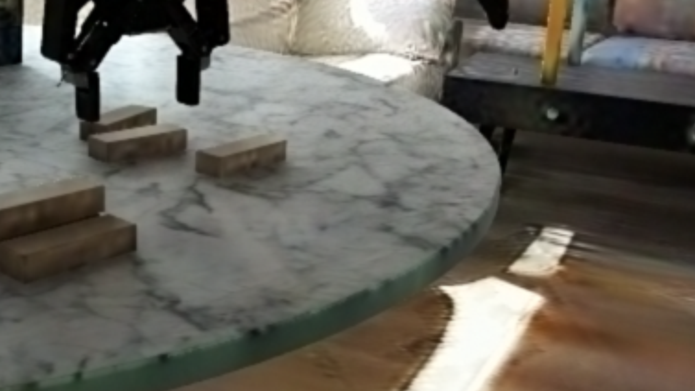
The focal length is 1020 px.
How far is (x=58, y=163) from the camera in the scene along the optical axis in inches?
28.30

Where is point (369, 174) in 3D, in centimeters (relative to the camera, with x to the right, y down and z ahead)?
(1.6, -1.5, 74.5)

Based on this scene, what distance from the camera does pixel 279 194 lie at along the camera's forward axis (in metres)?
0.683

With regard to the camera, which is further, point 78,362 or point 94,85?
point 94,85

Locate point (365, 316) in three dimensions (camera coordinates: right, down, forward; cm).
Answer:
(0.9, 6.4, 53.9)

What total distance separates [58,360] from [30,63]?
70.6cm

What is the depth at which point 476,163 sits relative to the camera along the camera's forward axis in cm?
79.5

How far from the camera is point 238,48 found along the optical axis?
1.243 meters

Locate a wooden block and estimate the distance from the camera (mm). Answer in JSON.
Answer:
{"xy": [113, 148], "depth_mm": 724}

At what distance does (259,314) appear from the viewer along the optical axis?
0.494 metres

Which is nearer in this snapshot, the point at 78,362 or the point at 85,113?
the point at 78,362

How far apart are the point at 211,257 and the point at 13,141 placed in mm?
284

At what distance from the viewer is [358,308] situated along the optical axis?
53.1cm

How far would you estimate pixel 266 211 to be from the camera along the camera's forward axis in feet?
2.123

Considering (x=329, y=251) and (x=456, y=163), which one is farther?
(x=456, y=163)

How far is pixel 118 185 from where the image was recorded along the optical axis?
0.678 meters

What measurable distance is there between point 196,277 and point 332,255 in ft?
0.280

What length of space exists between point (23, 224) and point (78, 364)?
0.420 feet
